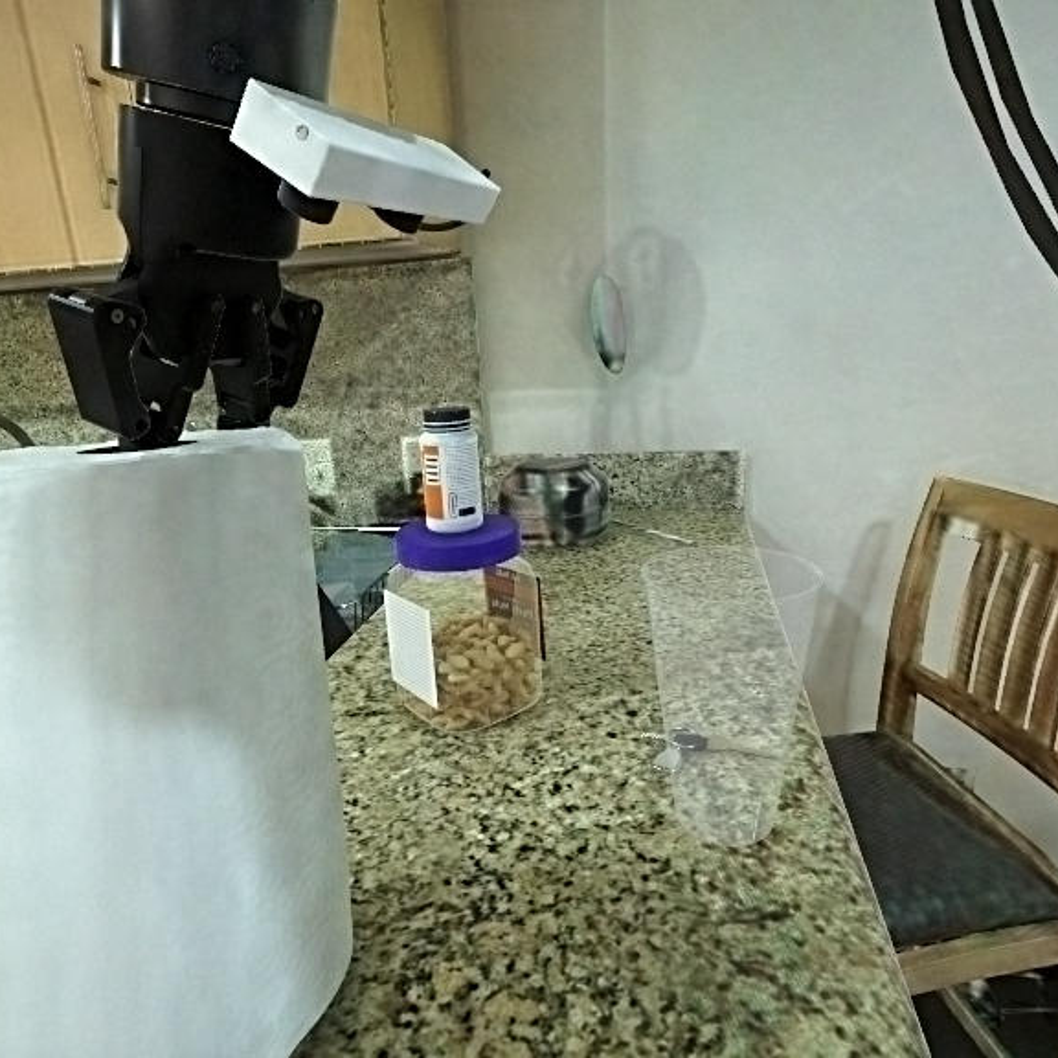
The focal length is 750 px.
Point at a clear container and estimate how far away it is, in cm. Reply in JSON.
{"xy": [731, 645], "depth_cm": 44.4}
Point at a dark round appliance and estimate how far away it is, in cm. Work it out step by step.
Pixel: (583, 515)
Edges: (497, 502), (609, 502)
Apparent span = 609 - 497 = 112 px
Physical span ≈ 17.8 cm
Depth = focal length * physical span / apparent span = 750 * 17.8 / 112 = 119.2 cm
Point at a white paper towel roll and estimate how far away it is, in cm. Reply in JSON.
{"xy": [149, 697], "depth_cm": 29.3}
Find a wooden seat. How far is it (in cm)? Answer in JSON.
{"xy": [963, 878], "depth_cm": 91.1}
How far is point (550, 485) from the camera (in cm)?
115.0
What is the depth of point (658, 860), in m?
0.50
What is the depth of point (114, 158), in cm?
110.5
